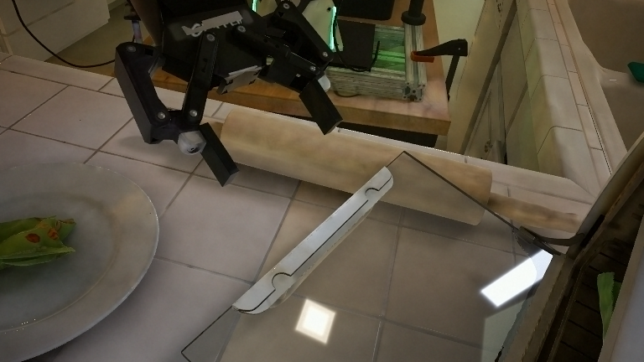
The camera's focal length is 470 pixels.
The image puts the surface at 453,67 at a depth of 89.8 centimetres.
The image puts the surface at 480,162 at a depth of 55.3 centimetres.
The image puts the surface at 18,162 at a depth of 48.1 centimetres.
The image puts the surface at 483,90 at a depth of 137.3 centimetres.
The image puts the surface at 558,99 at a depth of 69.2 centimetres.
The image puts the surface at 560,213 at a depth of 44.4 centimetres.
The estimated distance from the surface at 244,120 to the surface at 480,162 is 28.2 centimetres.
